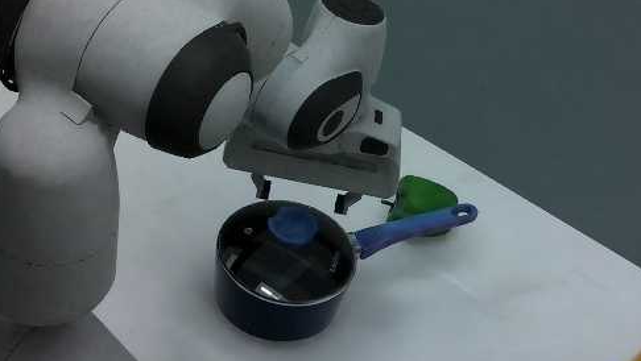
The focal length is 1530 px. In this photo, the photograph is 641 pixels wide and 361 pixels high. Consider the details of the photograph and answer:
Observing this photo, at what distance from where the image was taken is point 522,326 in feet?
6.484

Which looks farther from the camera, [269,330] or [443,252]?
[443,252]

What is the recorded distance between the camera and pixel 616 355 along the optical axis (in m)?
1.971

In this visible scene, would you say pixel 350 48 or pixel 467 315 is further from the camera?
pixel 467 315

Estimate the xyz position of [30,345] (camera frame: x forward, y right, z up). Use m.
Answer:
(1.325, -0.249, -0.143)

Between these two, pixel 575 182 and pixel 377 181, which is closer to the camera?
pixel 377 181

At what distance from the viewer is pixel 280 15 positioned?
1.305 meters

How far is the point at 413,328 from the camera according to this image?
1.938 metres

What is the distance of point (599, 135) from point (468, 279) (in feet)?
5.066

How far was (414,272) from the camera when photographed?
2.010m

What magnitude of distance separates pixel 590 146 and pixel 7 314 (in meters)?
2.357

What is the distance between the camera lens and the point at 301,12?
3596 mm

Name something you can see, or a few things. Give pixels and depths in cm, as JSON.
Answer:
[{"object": "dark blue pot", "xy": [296, 323], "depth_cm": 184.7}]

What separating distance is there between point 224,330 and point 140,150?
32.4cm

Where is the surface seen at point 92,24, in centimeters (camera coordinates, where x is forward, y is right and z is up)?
(115.0, -17.1, 11.7)

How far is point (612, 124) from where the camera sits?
11.533 ft

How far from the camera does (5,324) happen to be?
132.0cm

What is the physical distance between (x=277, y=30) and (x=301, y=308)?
59.0 centimetres
